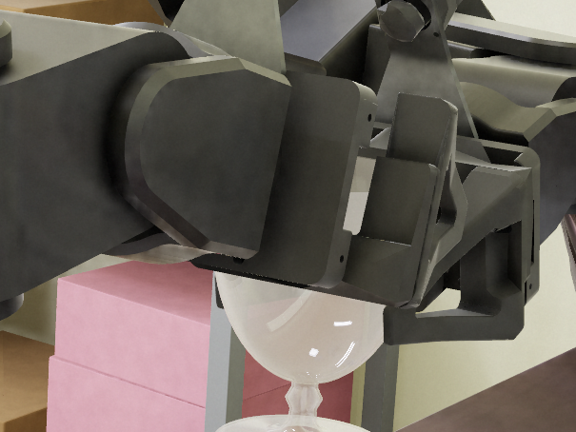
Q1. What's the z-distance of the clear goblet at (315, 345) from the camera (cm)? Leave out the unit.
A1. 74.3

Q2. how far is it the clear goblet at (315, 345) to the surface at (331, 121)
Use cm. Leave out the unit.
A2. 11.9

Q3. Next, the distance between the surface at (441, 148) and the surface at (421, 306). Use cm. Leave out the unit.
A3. 17.6

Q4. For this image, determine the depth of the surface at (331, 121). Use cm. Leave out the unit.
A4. 65.0

